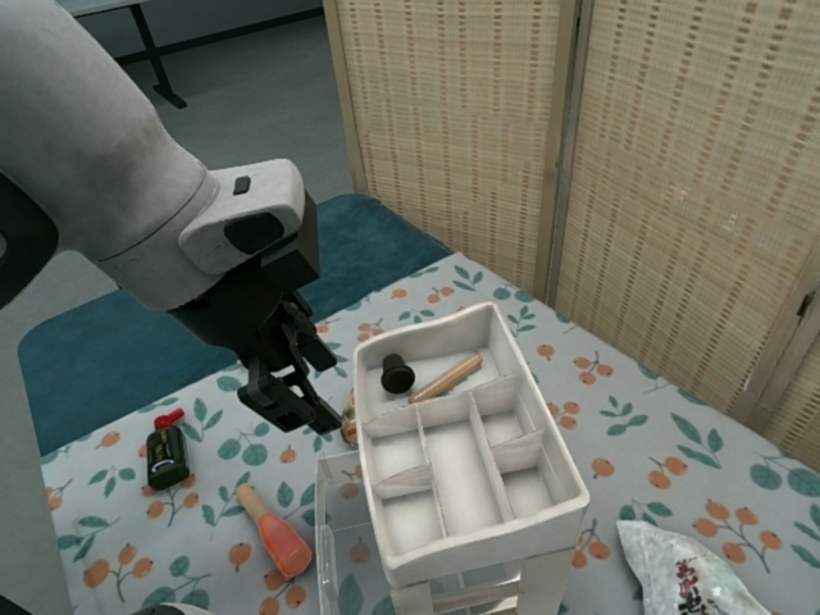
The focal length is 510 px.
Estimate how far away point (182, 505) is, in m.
0.617
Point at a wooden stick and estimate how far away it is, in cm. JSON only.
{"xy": [472, 361], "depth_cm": 47.6}
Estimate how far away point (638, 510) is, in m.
0.565
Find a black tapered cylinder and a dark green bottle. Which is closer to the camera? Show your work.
Black tapered cylinder: pixel (397, 369), depth ≈ 45.3 cm
Dark green bottle: pixel (165, 474), depth ≈ 61.8 cm
Comparison: 45.3 < 61.8
Closer to the camera: black tapered cylinder
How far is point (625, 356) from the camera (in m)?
0.731
